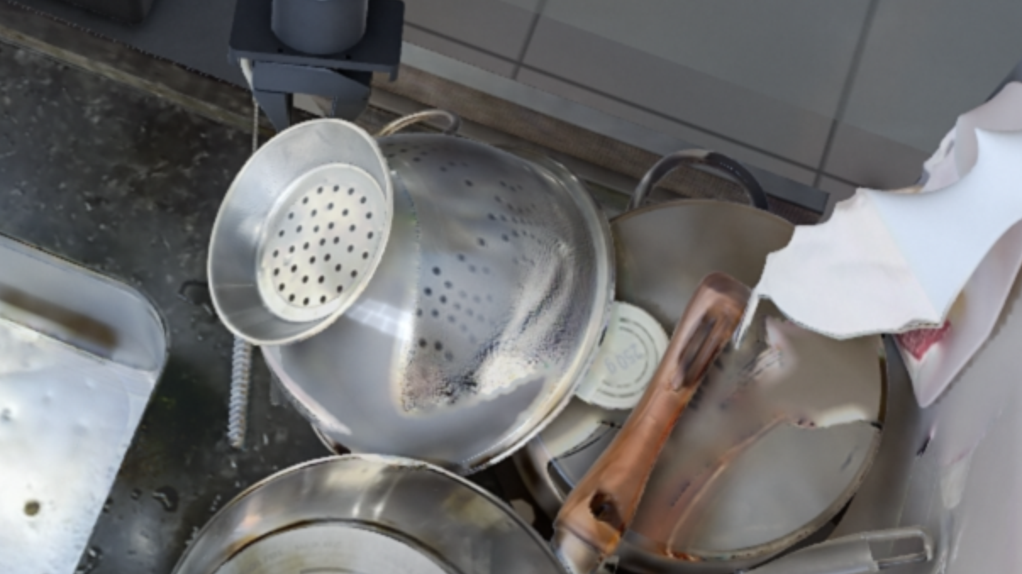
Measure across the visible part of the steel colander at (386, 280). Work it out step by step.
Real span: about 23.1 cm
Endpoints: (208, 252), (609, 317)
Span in the image = sqrt((609 - 208)^2 + (317 - 252)^2) = 406 px
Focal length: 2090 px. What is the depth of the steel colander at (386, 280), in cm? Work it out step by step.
Depth = focal length * real span / span in the image = 2090 * 23.1 / 406 = 118.9 cm
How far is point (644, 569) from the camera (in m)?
1.230
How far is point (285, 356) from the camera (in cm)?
117.8
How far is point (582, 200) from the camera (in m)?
1.227
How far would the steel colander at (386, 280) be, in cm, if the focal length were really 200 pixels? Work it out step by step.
Depth = focal length * real span / span in the image = 200 * 23.1 / 406 = 11.4 cm
